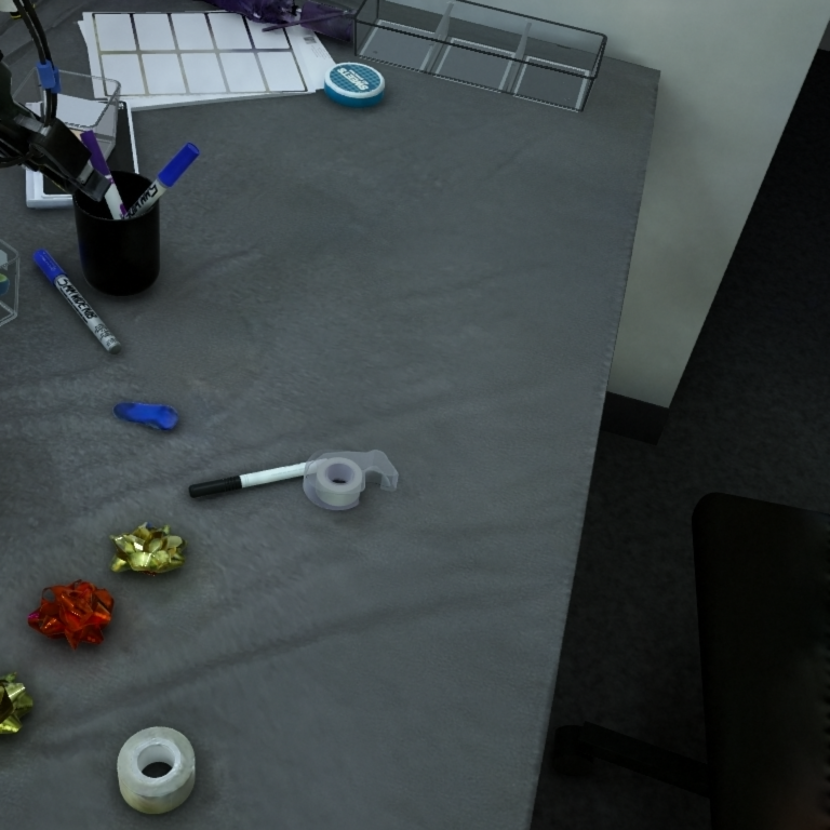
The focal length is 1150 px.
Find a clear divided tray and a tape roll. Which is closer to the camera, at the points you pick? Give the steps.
Clear divided tray: pixel (445, 39), depth ~ 164.0 cm
Tape roll: pixel (181, 776), depth ~ 81.0 cm
Compare the depths: 81.0 < 164.0
Closer to the camera: tape roll
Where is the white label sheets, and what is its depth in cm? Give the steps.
Location: (186, 68)
Edges: (88, 54), (301, 54)
Size in pixels = 301 - 88 = 213 px
Physical size ~ 27.8 cm
Distance from the camera = focal length * physical size / size in pixels = 1150 * 27.8 / 213 = 150.1 cm
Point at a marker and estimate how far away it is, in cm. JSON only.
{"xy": [67, 291], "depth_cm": 115.9}
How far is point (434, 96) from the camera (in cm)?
153.8
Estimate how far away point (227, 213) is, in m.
1.31
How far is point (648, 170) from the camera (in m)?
1.78
